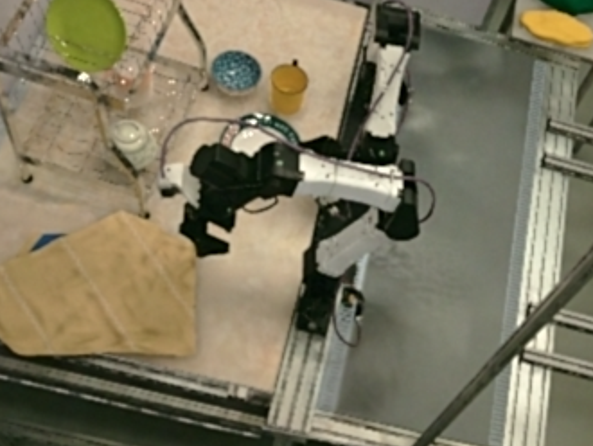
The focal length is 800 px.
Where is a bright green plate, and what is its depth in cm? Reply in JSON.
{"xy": [94, 9], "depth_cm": 147.1}
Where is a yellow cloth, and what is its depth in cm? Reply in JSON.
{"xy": [49, 303], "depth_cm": 161.5}
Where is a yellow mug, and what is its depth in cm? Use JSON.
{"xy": [281, 83], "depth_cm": 193.0}
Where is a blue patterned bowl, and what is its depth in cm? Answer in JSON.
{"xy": [234, 76], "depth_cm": 193.1}
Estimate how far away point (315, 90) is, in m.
1.975
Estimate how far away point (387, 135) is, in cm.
164.8
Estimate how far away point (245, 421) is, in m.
1.656
